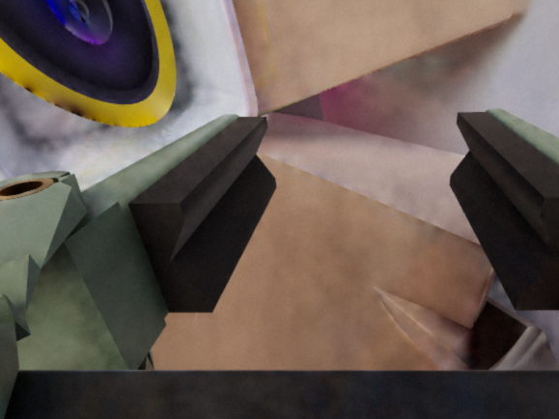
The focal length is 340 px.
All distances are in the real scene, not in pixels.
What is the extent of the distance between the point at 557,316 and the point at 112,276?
0.189 m

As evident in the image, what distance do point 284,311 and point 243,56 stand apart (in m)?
0.140

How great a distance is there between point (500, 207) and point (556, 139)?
0.017 metres

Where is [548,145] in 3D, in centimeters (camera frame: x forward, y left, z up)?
(5.3, -5.0, 1.2)

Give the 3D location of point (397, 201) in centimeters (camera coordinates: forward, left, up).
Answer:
(14.3, -5.4, 0.4)

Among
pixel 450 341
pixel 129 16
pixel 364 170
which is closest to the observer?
pixel 450 341

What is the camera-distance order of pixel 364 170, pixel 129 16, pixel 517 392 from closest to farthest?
pixel 517 392 → pixel 129 16 → pixel 364 170

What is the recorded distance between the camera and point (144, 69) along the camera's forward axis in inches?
7.25

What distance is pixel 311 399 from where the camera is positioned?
0.022 metres

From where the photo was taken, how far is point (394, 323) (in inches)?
5.25

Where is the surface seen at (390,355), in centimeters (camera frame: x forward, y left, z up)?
(13.6, -4.7, -6.0)

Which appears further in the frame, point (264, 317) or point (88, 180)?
point (264, 317)

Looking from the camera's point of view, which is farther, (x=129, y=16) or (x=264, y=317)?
(x=264, y=317)

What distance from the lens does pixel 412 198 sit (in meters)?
0.153

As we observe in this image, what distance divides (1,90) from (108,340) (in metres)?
0.185

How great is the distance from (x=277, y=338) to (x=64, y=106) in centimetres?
14.7

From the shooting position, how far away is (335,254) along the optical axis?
0.160 meters

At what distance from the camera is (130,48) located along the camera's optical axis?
17.8cm

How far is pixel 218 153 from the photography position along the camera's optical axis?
2.80 inches

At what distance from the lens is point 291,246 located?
0.616 ft

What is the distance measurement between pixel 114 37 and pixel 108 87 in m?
0.023

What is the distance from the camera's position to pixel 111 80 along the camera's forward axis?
173 mm

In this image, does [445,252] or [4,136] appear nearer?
[445,252]
